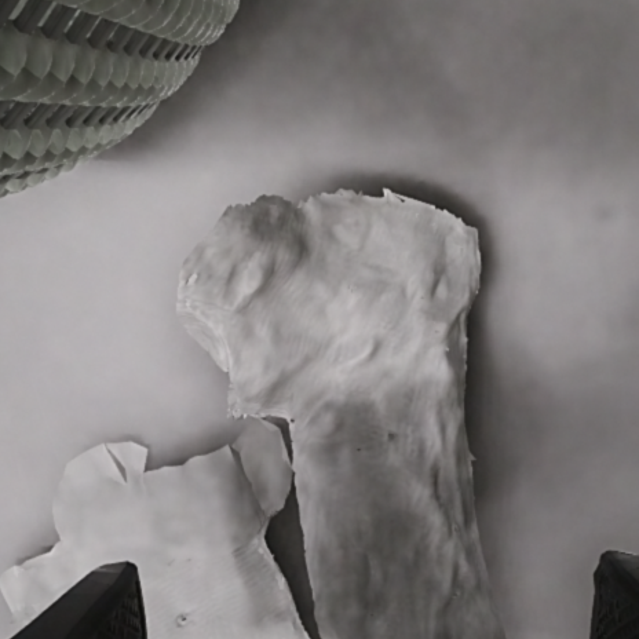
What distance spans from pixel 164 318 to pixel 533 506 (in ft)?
0.24

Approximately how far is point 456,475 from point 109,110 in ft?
0.24

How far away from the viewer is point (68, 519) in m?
0.17

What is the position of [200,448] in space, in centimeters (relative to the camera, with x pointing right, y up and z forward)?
(-2.2, -2.4, 16.6)

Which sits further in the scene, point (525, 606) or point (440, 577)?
point (525, 606)

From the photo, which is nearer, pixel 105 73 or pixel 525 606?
pixel 105 73

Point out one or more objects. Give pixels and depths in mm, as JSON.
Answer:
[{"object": "crumpled white tissue", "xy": [327, 358], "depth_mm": 135}]

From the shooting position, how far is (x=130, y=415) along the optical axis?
0.553 feet

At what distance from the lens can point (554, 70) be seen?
0.468 ft

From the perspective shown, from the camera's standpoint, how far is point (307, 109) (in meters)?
0.15

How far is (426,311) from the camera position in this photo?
0.444 feet

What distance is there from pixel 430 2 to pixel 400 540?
0.09 metres

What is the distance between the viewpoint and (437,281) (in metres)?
0.14

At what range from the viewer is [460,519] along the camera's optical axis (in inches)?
5.28

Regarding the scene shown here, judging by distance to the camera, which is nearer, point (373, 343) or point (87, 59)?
point (87, 59)

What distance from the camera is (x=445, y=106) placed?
147 millimetres

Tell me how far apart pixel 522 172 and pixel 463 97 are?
16mm

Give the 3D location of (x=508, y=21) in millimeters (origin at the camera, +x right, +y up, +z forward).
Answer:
(31, 49, 143)
